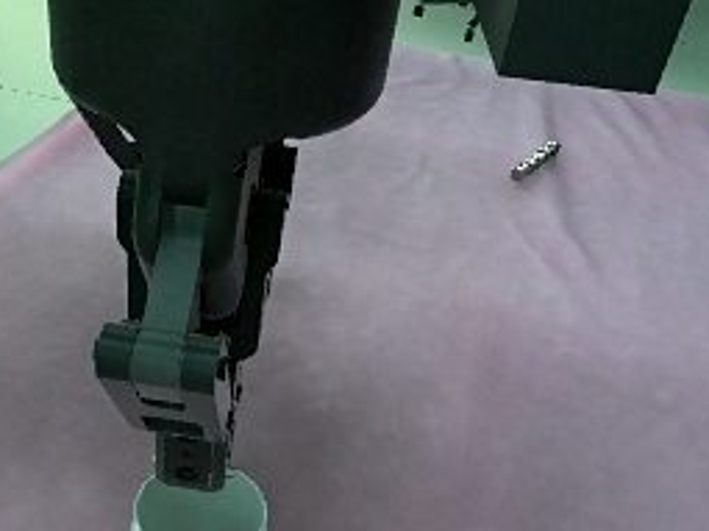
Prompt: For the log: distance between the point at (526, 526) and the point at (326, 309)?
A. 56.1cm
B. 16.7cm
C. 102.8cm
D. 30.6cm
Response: B.

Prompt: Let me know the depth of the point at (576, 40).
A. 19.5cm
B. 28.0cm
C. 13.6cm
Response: C.

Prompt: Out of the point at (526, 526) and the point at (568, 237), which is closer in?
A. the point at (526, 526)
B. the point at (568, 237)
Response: A.

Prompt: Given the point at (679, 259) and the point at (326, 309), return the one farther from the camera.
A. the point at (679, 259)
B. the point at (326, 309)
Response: A.

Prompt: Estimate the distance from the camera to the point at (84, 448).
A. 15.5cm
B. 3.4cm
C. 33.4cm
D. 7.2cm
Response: C.

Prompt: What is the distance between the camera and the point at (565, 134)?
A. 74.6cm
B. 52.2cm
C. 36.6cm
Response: A.

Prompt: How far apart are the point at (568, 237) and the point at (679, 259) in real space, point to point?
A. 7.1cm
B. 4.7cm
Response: A.

